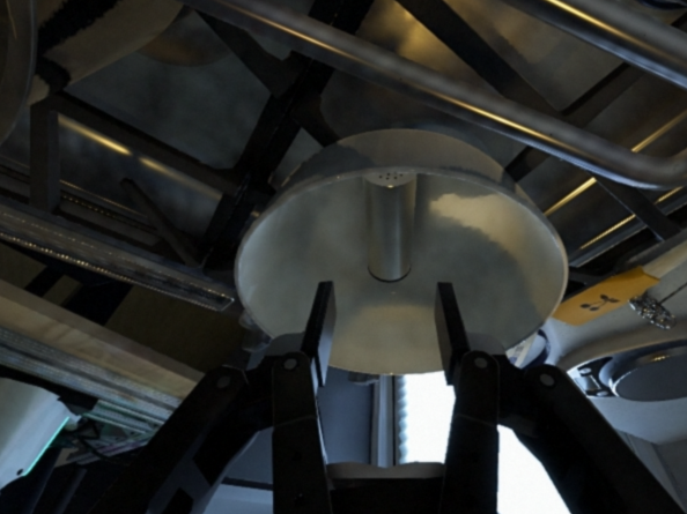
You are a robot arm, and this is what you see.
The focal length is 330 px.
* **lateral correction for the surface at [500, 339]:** right
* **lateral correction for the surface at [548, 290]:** right
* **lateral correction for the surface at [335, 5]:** left
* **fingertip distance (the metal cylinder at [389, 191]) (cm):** 5.5
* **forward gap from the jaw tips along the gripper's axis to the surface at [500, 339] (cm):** 3.9
